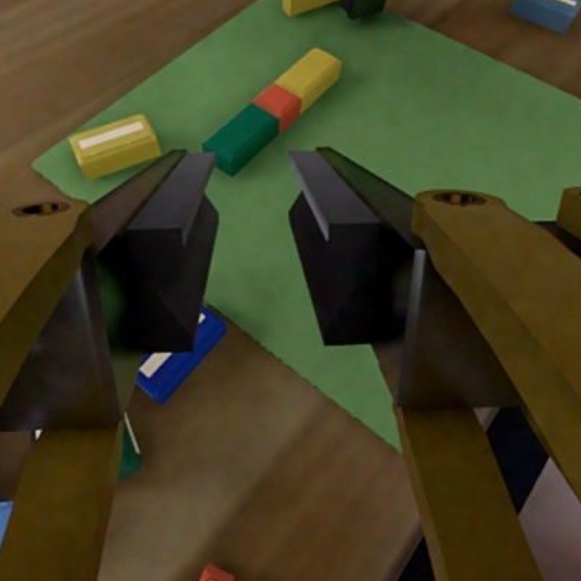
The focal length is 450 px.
The distance of the yellow brick at 116,138 from the surface at 164,139 is about 0.9 inches.
Of the blue-grey brick at 547,2 and the surface at 346,139, the one with the larger depth is the blue-grey brick at 547,2.
The camera sees the yellow brick at 116,138 at a depth of 6.9 inches.
The depth of the surface at 233,195 minus the depth of the surface at 6,247 comes out to 5.6 inches.
The distance between the camera and the surface at 164,139 comes out to 7.5 inches.
From the viewpoint of this photo, the surface at 334,211 is 2.7 inches away.
